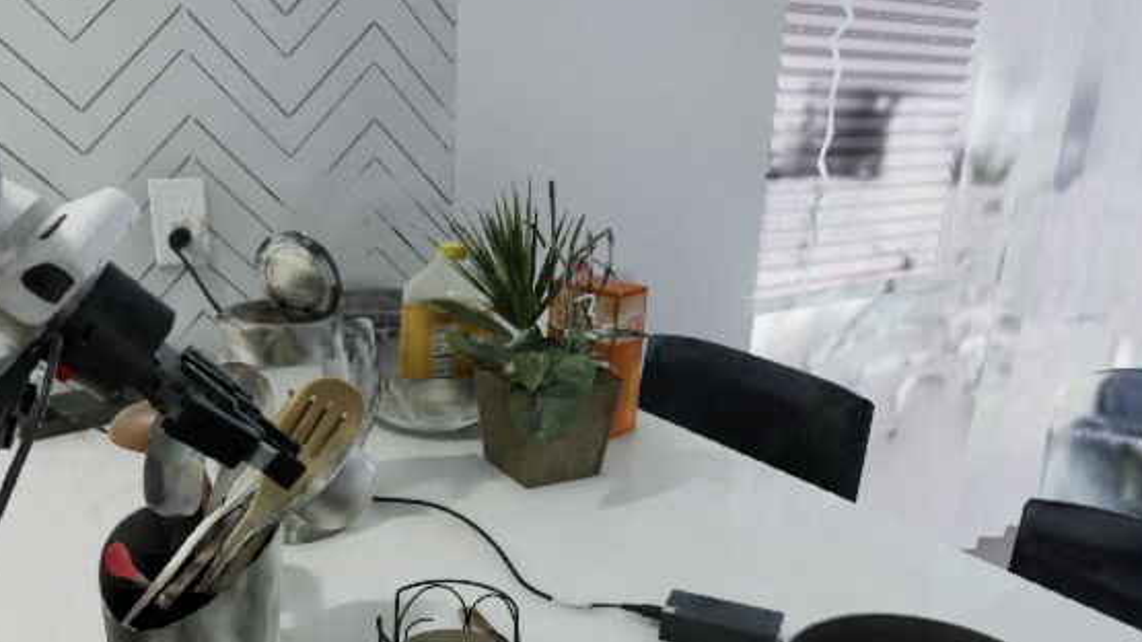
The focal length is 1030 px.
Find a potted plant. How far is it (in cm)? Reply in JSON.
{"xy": [544, 420], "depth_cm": 117.1}
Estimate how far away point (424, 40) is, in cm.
168.6
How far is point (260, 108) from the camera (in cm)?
155.7
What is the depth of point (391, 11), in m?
1.637
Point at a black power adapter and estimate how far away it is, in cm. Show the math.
Pixel: (677, 624)
Edge pixels: (660, 612), (779, 639)
Span in the image = sqrt((779 - 660)^2 + (639 - 612)^2) = 122 px
True span ≈ 10.9 cm
Distance from the camera = focal length * true span / span in the image = 1030 * 10.9 / 122 = 92.0 cm
